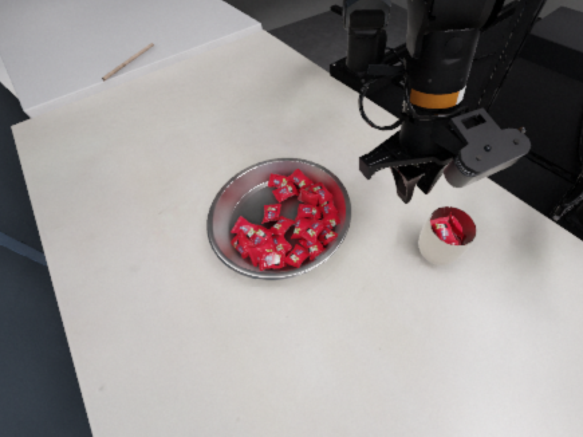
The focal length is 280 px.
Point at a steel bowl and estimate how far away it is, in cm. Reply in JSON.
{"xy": [244, 203], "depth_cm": 51.8}
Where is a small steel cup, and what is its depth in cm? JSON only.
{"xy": [437, 247], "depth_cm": 40.2}
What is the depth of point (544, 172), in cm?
58.3
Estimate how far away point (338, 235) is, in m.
0.445
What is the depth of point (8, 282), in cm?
80.5
